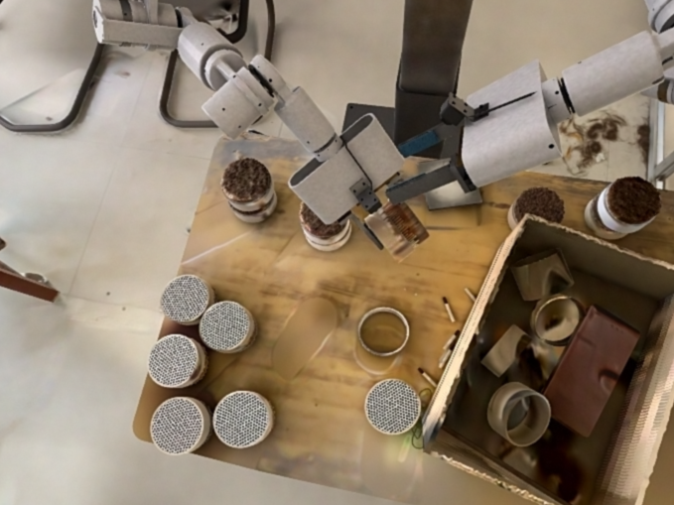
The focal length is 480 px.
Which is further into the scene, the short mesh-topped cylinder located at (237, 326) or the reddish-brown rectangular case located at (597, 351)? short mesh-topped cylinder
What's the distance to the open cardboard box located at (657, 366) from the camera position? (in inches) 29.8
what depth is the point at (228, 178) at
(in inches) 37.4
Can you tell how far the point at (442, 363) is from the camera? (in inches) 35.5
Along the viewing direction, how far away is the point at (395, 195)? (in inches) 22.3
